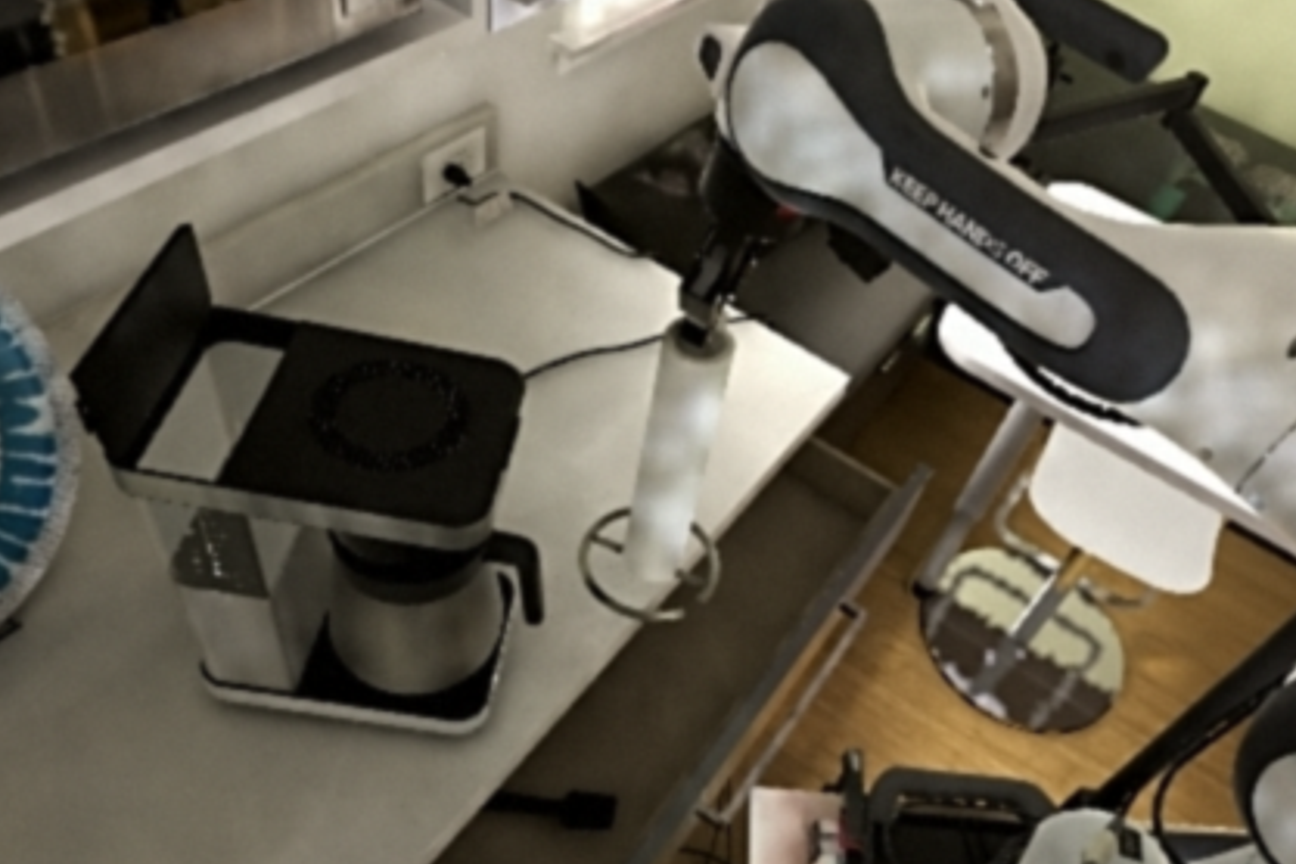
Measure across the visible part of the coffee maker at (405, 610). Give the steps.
Actual size ≈ 18.2 cm
Edges: (330, 610), (543, 610)
Apparent size = 543 - 330 = 213 px
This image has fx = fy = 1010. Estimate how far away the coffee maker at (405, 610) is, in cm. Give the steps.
Depth = focal length × actual size / apparent size = 1010 × 18.2 / 213 = 86.3 cm
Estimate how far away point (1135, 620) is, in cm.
245.1
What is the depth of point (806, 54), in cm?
44.8
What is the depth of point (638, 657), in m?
1.24
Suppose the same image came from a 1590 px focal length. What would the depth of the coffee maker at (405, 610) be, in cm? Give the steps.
Depth = focal length × actual size / apparent size = 1590 × 18.2 / 213 = 135.9 cm
